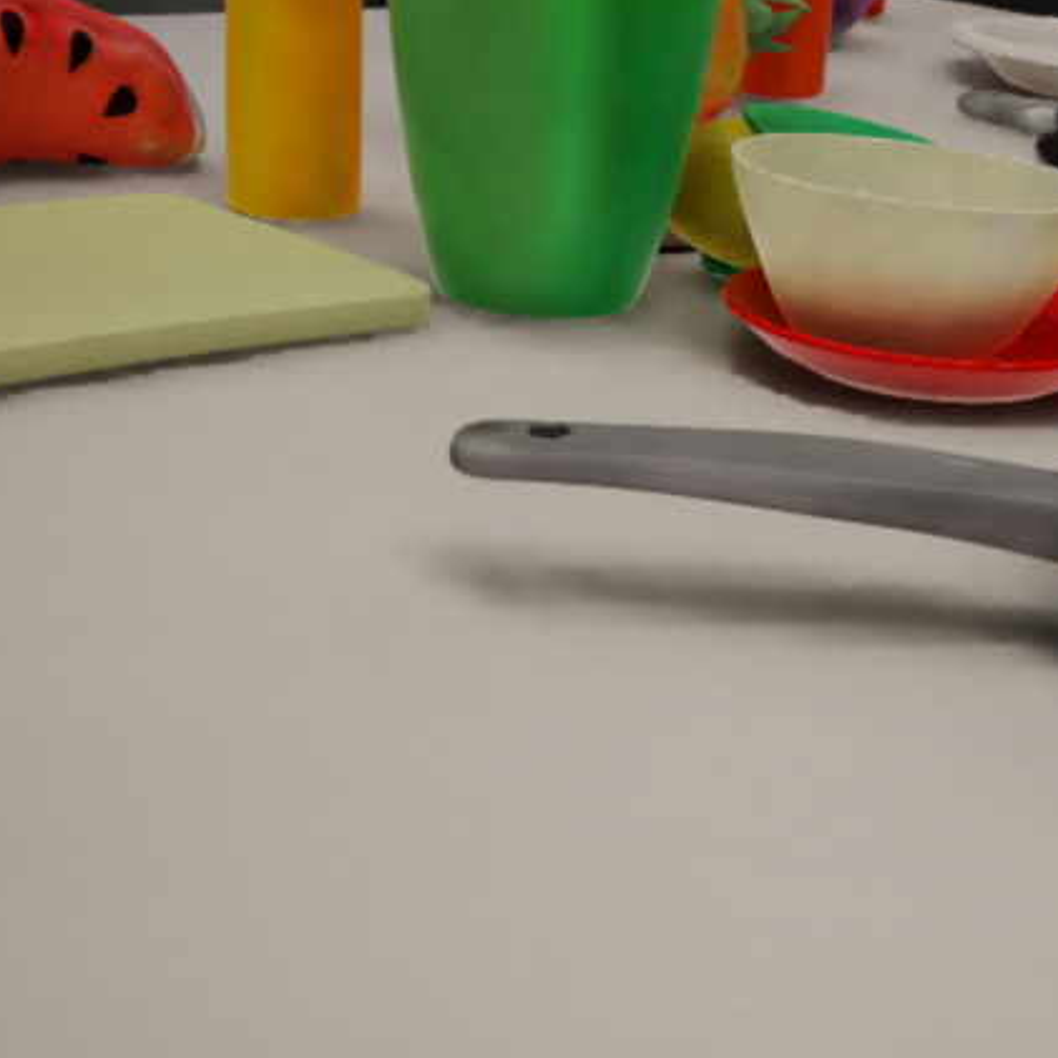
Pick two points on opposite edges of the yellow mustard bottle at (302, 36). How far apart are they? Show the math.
Physical size ≈ 3.4 cm
Opposite edges: (226, 36), (361, 36)
Apparent size = 361 − 226 = 135 px
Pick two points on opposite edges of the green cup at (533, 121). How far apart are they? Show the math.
Physical size ≈ 6.5 cm
Opposite edges: (400, 110), (690, 134)
Apparent size = √((690 − 400)² + (134 − 110)²) = 291 px
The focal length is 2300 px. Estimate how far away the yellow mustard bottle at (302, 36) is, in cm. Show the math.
Depth = focal length × physical size ÷ apparent size = 2300 × 3.4 ÷ 135 = 57.9 cm
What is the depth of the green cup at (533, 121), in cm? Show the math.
Depth = focal length × physical size ÷ apparent size = 2300 × 6.5 ÷ 291 = 51.4 cm
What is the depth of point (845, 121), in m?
0.553
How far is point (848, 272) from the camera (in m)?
0.467
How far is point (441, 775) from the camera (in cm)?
29.7
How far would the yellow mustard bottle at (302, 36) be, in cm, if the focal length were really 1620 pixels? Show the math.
Depth = focal length × physical size ÷ apparent size = 1620 × 3.4 ÷ 135 = 40.8 cm
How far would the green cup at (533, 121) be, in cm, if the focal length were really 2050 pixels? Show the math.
Depth = focal length × physical size ÷ apparent size = 2050 × 6.5 ÷ 291 = 45.8 cm
